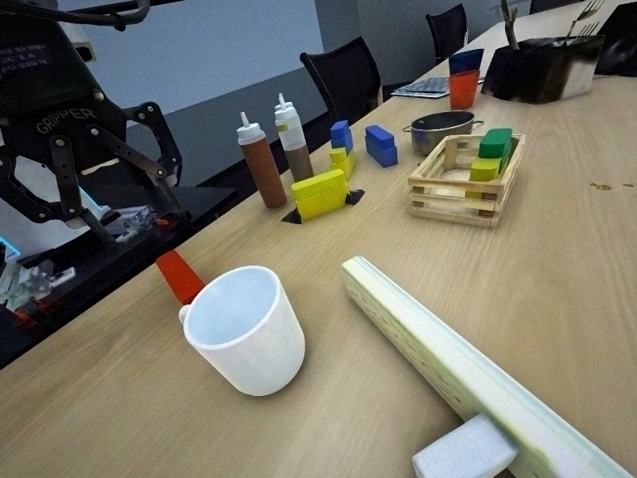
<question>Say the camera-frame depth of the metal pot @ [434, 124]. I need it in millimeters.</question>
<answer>approx. 578 mm</answer>
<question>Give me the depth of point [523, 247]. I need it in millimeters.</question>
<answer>approx. 282 mm</answer>
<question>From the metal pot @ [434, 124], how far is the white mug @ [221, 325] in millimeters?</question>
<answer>approx. 603 mm</answer>
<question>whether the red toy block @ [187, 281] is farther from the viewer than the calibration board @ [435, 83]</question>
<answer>nope</answer>
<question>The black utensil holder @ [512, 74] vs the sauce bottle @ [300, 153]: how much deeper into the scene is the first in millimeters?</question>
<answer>approx. 150 mm</answer>
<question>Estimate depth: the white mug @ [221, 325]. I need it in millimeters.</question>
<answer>approx. 234 mm</answer>
